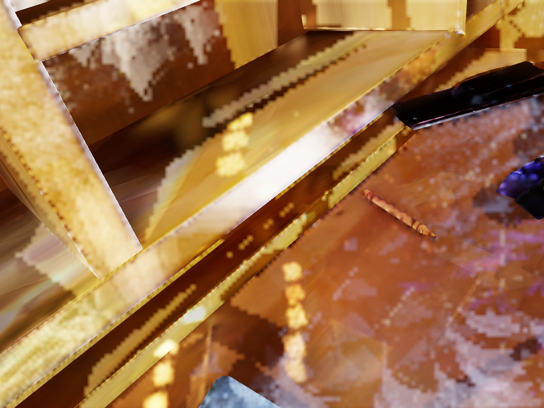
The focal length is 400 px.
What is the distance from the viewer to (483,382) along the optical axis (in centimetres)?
24.7

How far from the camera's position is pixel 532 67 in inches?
19.41

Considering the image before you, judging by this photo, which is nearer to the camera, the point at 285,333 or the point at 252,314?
the point at 285,333

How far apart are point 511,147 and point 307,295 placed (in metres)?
0.281

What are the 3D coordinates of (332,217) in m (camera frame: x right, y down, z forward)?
(0.061, 0.014, 0.403)

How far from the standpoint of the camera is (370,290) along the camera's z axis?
1.052 feet

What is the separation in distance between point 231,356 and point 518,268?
22.6 cm

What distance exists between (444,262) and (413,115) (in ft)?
0.691

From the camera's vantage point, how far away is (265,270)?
0.365m

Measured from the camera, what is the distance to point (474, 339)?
27.0 cm

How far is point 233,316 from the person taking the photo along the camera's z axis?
12.97 inches

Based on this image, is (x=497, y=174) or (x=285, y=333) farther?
(x=497, y=174)

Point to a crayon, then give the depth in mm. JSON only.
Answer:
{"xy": [373, 196], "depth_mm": 403}

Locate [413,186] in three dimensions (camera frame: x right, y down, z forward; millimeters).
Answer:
(144, -17, 414)

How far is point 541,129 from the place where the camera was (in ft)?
1.465

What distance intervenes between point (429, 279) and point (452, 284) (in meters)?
0.017

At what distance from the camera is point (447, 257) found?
0.330 m
